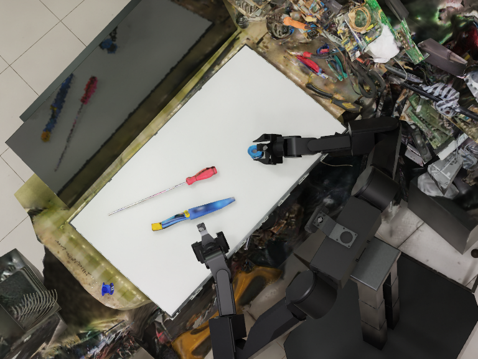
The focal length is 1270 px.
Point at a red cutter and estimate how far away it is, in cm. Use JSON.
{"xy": [306, 62], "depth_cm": 465.4}
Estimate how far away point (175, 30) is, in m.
4.476
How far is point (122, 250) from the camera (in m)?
4.471
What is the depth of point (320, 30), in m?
4.542
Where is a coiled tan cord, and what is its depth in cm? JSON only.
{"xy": [352, 21], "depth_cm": 452.1}
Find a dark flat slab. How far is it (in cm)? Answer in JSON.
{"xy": [450, 58], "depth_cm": 443.5}
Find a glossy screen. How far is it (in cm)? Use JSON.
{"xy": [91, 139], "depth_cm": 446.3}
